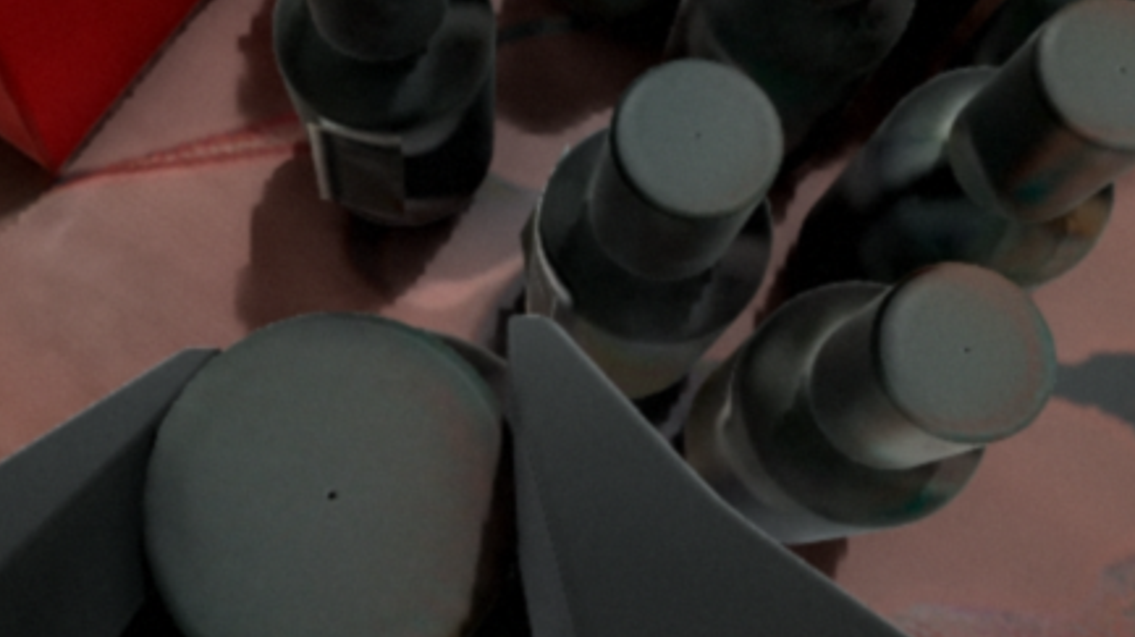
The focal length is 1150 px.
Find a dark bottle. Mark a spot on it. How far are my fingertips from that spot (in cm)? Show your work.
Where the fingertips would meet: pixel (369, 405), depth ≈ 8.3 cm
Dark bottle: pixel (1039, 200), depth ≈ 15.4 cm
Ahead = object depth − fingertip depth = 15.4 − 8.3 = 7.1 cm
Right of the fingertips ≈ 8.3 cm
Down from the fingertips ≈ -1.7 cm
Total distance = √(ahead² + right² + down²) = √(7.1² + 8.3² + (-1.7)²) = 11.1 cm
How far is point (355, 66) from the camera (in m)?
0.171
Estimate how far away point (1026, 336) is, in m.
0.129
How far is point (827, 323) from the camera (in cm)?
15.9
